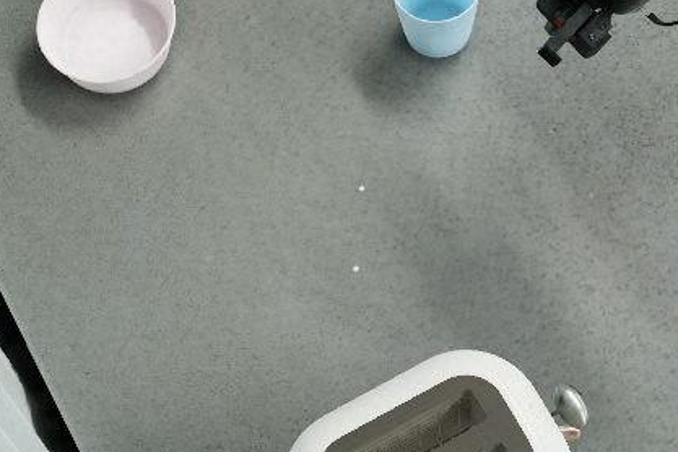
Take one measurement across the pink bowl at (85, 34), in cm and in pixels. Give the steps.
Physical size ≈ 12.4 cm
Edges: (40, 9), (170, 41)
Size in the image = √((170 − 40)² + (41 − 9)²) = 134 px
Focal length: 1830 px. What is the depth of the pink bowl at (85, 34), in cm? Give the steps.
Distance from the camera = focal length × physical size / size in the image = 1830 × 12.4 / 134 = 169.3 cm
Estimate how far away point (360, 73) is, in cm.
163.4
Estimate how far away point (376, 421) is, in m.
1.307
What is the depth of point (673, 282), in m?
1.533
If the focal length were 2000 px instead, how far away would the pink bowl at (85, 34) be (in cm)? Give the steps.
Distance from the camera = focal length × physical size / size in the image = 2000 × 12.4 / 134 = 185.1 cm
